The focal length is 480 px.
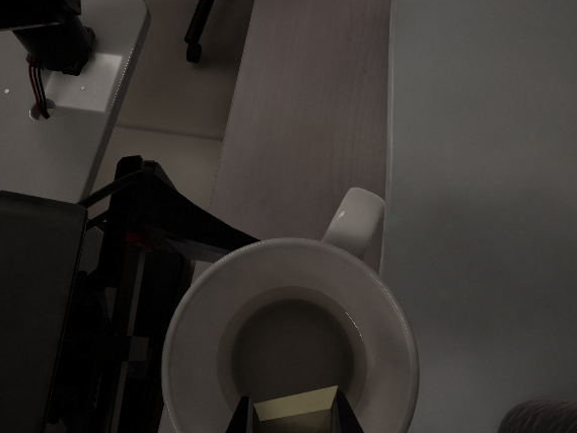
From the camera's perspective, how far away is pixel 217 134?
52.64 inches

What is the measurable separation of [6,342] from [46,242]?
1.02 inches

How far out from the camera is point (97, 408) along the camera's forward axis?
7.63 inches

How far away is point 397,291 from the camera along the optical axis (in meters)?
0.379

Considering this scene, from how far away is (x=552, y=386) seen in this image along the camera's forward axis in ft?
1.166

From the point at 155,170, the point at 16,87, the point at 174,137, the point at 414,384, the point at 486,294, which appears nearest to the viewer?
the point at 414,384

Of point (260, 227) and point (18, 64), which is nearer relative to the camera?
point (260, 227)

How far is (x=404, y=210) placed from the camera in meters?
0.401

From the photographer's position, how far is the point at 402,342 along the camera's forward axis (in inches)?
6.29

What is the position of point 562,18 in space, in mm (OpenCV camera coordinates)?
(265, -191, 464)

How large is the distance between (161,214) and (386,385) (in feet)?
0.363

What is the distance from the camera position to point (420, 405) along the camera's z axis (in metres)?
0.352

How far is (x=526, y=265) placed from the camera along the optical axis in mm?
385

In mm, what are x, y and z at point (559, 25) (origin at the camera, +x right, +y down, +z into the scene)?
(260, -183, 461)

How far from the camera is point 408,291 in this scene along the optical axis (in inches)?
14.91

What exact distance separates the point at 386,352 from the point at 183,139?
48.25 inches

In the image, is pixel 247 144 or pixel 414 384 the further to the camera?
pixel 247 144

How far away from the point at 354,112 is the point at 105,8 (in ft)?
0.967

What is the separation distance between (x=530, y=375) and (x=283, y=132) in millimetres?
306

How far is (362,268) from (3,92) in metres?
0.477

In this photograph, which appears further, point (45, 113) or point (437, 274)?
point (45, 113)

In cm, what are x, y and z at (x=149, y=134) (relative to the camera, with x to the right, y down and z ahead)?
(-39.1, -23.1, 133.8)

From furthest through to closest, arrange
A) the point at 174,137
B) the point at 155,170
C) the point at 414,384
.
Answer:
the point at 174,137
the point at 155,170
the point at 414,384
